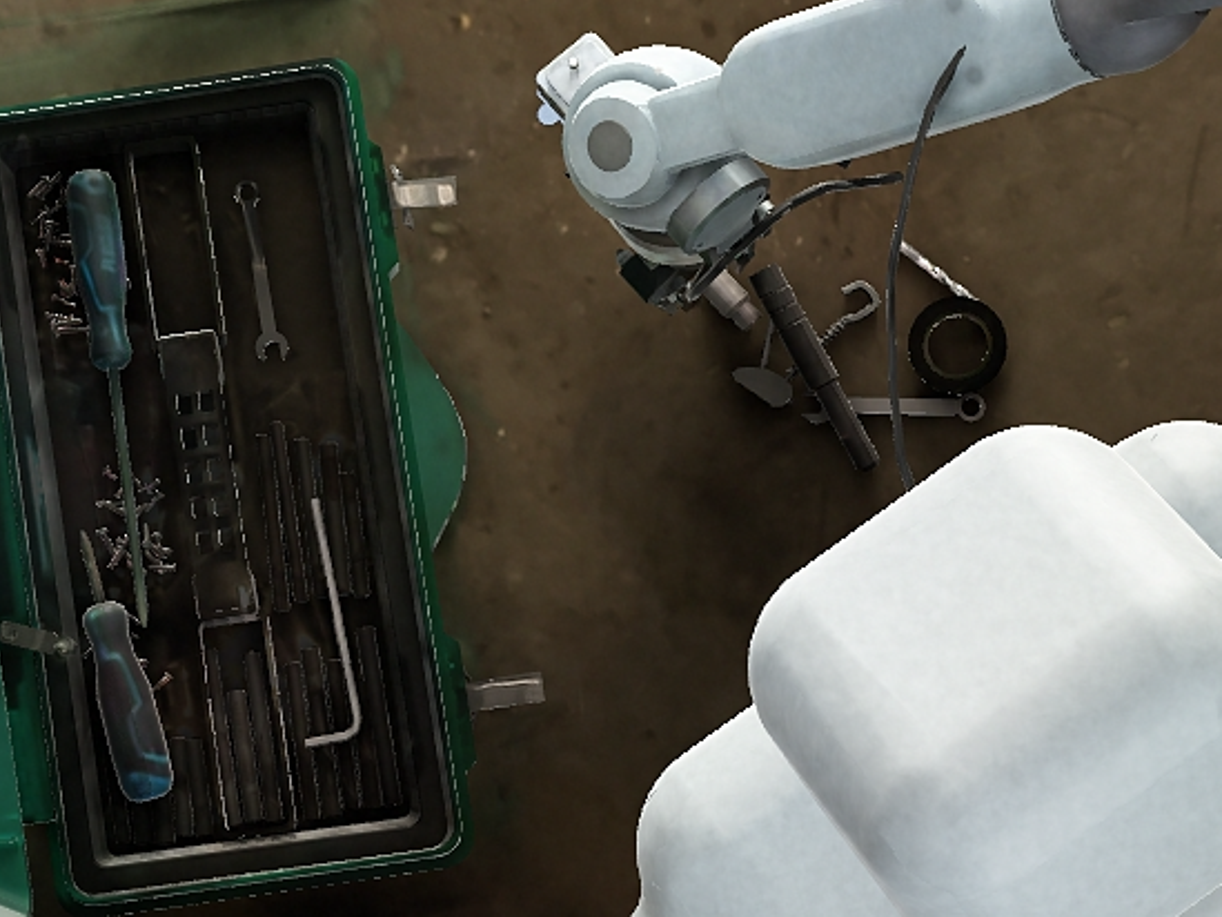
- Any idea how wide the tape roll near column 949, row 383 is?
- Side to side, the width of the tape roll near column 949, row 383 is about 0.06 metres.
- How far back from the lens is the tape roll near column 949, row 383?
- The tape roll near column 949, row 383 is at a depth of 2.25 metres.
- What is the depth value of the long blue-grey screwdriver near column 87, row 239?
- The z-distance from the camera to the long blue-grey screwdriver near column 87, row 239 is 2.17 metres.
